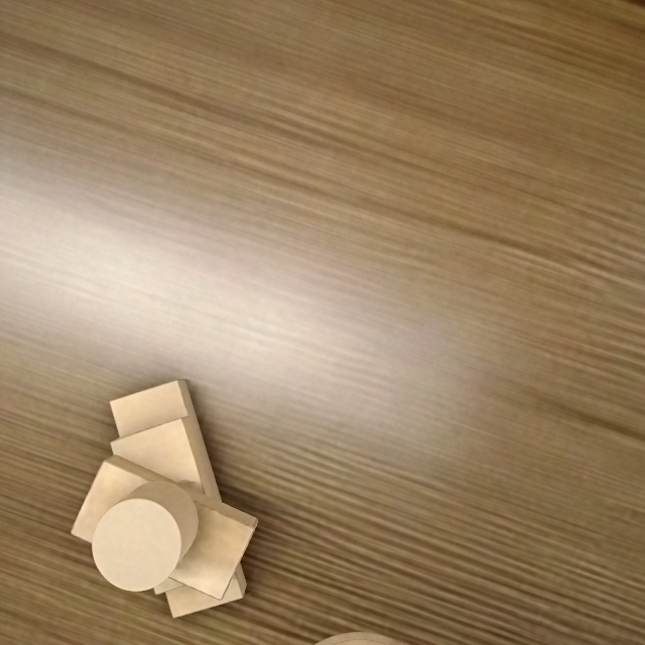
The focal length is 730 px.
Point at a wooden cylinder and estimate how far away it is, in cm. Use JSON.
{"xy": [130, 537], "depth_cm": 23.4}
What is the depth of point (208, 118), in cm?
31.5
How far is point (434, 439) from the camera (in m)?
0.310
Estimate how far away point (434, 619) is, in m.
0.308
